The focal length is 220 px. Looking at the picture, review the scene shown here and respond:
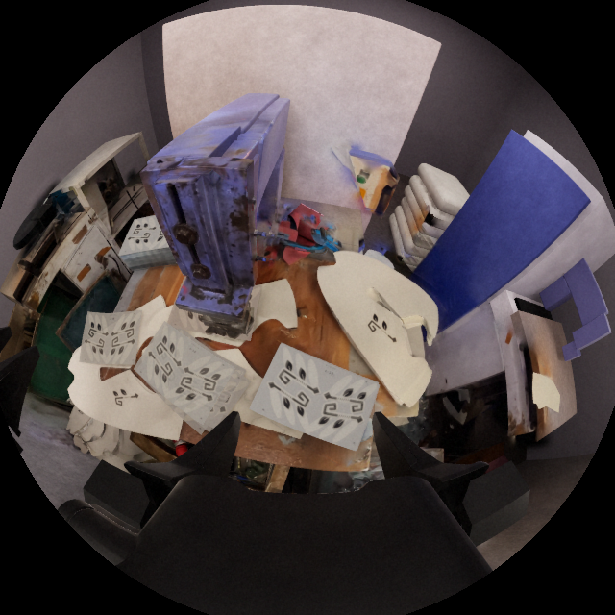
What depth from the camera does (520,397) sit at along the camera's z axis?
612 millimetres

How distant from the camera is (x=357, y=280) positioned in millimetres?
535

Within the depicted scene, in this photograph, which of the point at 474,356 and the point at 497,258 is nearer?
the point at 497,258

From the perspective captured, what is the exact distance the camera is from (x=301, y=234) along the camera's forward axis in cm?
54.2

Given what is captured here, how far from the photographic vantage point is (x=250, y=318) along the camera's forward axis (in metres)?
0.454

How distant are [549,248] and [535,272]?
15.3cm

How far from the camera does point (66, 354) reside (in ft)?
2.634

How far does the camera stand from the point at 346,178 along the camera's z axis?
60.3cm

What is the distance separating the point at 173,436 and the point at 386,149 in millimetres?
876

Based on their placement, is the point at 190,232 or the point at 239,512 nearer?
the point at 239,512

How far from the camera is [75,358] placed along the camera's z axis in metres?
0.345

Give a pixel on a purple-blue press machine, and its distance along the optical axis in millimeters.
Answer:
(222, 170), 169 millimeters

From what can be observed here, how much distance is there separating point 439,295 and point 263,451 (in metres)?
1.505

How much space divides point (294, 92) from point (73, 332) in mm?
1696

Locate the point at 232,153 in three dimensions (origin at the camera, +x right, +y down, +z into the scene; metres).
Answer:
(-0.089, -0.181, 0.207)

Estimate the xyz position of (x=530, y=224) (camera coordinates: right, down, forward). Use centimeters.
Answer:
(104.4, -38.9, 60.6)

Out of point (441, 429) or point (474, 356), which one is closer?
point (474, 356)

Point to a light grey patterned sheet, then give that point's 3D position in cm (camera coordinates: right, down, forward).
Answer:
(120, 336), at (-45.1, 7.1, 40.0)

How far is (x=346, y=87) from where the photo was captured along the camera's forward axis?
34.7 centimetres
